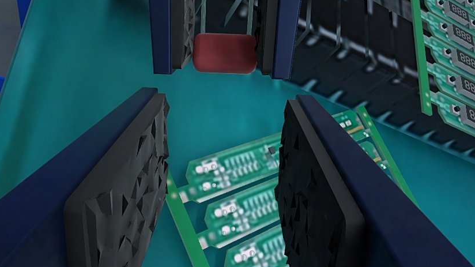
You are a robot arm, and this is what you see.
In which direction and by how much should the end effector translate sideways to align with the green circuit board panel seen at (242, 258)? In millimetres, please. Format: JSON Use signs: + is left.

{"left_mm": -6}

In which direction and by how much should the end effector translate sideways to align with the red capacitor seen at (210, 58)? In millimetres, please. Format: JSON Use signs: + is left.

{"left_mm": 4}

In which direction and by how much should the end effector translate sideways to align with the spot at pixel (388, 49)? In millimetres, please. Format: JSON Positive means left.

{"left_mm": -72}

